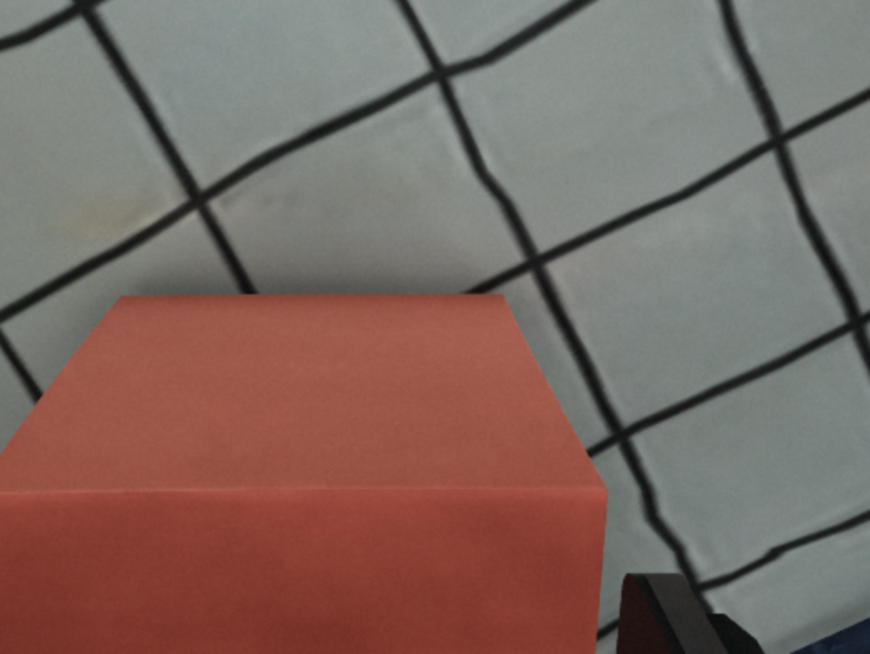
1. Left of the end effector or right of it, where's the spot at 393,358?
right
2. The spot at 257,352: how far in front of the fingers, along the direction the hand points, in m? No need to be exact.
approximately 0.01 metres
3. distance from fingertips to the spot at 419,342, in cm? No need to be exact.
approximately 4 centimetres
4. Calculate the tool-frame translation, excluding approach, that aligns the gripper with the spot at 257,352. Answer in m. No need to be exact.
0.01 metres to the left, 0.03 metres up
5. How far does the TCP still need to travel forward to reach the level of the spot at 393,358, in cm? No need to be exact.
approximately 1 centimetre
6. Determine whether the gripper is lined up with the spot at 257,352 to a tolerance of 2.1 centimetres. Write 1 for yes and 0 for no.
0
